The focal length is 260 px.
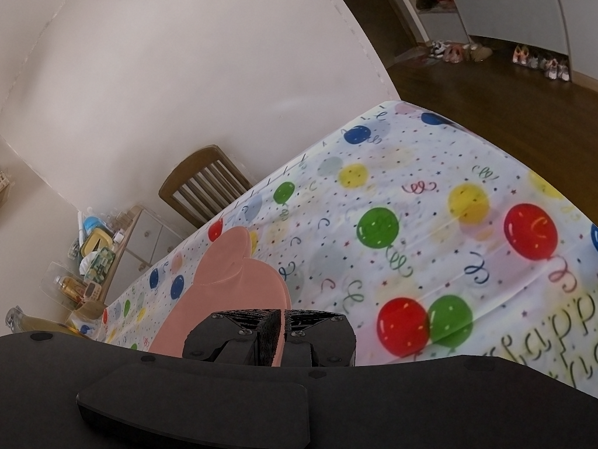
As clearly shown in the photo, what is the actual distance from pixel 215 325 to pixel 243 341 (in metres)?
0.020

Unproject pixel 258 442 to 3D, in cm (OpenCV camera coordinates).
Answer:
(-0.3, 1.5, 1.4)

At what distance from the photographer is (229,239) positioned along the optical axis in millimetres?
255

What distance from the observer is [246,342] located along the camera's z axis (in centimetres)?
7.6

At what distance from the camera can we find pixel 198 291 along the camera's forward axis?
226 mm

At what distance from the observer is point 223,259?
0.253 meters

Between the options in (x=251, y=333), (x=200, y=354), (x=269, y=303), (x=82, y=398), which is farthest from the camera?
(x=269, y=303)

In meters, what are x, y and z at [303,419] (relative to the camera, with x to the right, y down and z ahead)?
(0.000, 0.016, 0.017)

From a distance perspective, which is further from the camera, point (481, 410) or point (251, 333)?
point (251, 333)

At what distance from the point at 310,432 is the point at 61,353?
0.036 meters

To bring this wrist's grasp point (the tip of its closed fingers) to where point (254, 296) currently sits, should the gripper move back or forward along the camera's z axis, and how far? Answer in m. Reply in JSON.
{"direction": "forward", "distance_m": 0.044}

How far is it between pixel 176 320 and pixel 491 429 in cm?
25.5

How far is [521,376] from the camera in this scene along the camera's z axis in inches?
0.78

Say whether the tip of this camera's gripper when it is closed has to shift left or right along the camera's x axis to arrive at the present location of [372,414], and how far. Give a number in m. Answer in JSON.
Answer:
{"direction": "right", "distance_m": 0.017}

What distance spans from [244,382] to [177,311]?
235mm

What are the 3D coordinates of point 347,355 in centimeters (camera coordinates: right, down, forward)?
(1.4, 3.6, 6.6)

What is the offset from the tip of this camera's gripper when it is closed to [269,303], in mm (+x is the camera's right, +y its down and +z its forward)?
(-12, 0, 28)

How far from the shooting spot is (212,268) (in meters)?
0.248

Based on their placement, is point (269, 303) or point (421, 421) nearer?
point (421, 421)

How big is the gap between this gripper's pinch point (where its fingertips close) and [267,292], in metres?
0.035

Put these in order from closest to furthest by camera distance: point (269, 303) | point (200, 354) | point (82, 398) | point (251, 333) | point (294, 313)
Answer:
point (82, 398), point (200, 354), point (251, 333), point (294, 313), point (269, 303)

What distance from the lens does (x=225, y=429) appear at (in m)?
0.015

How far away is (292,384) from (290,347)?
0.054 meters

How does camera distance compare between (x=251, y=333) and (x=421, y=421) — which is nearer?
(x=421, y=421)

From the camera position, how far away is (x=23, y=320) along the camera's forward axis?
35.3 centimetres

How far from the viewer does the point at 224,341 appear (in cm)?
7.6
